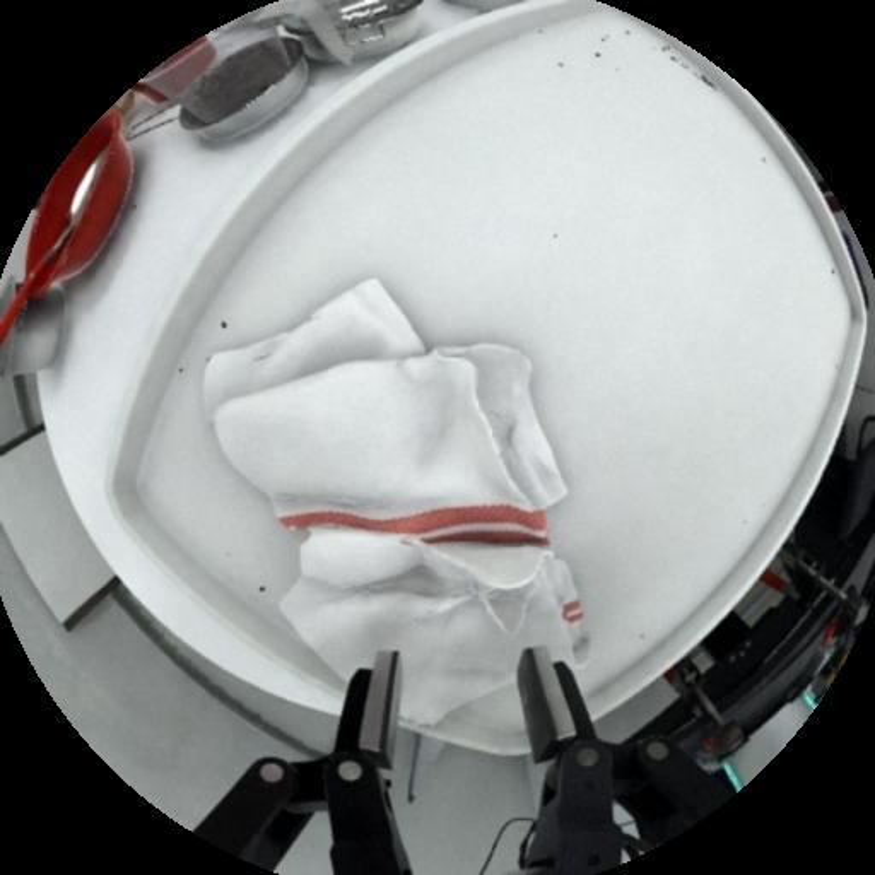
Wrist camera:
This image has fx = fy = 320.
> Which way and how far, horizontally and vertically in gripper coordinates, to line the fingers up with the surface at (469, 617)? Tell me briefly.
It's 0.8 centimeters right and 2.7 centimeters down.
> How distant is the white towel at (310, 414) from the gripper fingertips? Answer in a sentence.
The separation between the fingertips and the white towel measures 11.3 centimeters.
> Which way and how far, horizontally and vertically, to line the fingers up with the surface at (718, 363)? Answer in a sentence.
Pointing the fingers straight at the surface at (718, 363) calls for a shift of 16.8 centimeters right and 10.5 centimeters up.
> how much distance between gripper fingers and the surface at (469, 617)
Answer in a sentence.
Measured from the fingertips, the surface at (469, 617) is 5.5 centimeters away.
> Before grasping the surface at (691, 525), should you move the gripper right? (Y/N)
Y
